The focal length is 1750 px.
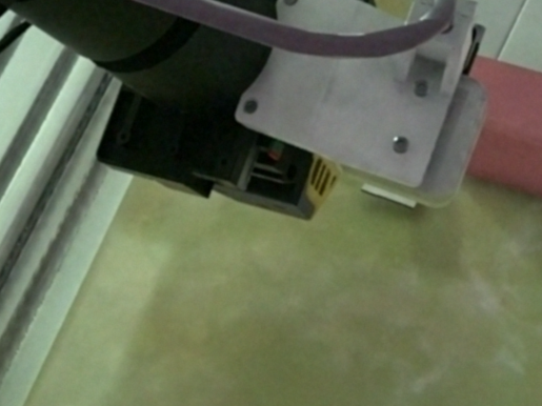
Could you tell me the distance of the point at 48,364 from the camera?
0.688 metres

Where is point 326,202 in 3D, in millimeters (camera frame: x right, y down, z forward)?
(23, 0, 740)

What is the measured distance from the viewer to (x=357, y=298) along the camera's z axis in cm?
70.6

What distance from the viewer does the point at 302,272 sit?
2.348 feet

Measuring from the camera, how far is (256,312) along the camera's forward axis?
0.703 metres

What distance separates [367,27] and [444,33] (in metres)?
0.037

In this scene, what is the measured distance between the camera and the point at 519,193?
2.431ft

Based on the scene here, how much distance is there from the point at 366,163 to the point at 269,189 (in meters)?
0.066

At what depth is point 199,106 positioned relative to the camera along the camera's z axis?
1.962 feet

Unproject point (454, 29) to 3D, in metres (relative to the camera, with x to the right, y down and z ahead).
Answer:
(0.057, -0.054, 0.555)

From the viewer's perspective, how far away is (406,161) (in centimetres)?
57.3

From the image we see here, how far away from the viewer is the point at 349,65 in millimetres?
581

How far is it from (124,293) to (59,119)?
10.5cm

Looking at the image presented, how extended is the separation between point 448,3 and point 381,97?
0.088 m

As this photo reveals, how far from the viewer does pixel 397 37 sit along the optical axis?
18.02 inches

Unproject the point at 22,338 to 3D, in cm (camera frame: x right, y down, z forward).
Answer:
(-10.4, 5.7, 73.2)
